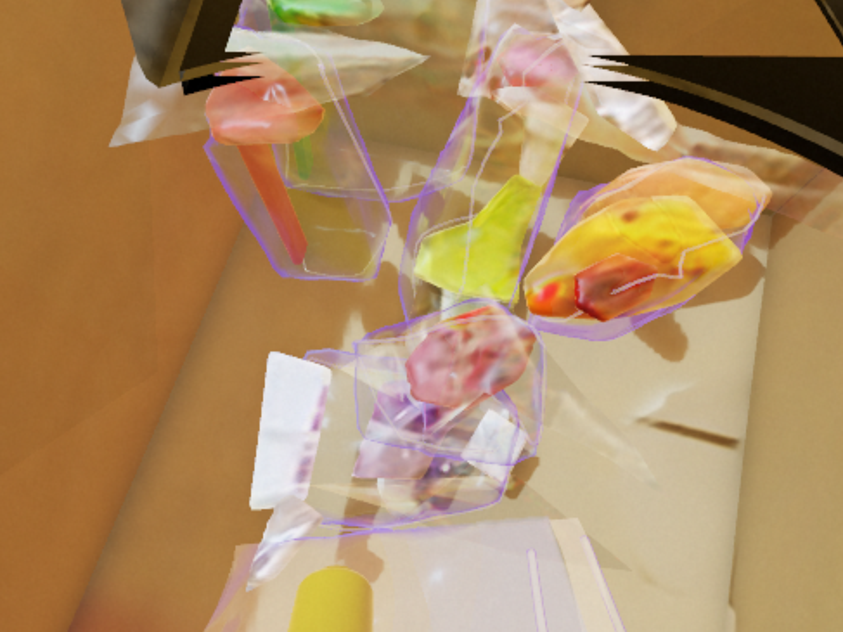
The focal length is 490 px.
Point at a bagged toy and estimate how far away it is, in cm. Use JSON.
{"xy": [639, 269], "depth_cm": 19.0}
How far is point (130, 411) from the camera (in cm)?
23.4
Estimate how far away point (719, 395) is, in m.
0.250
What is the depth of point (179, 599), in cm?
23.1
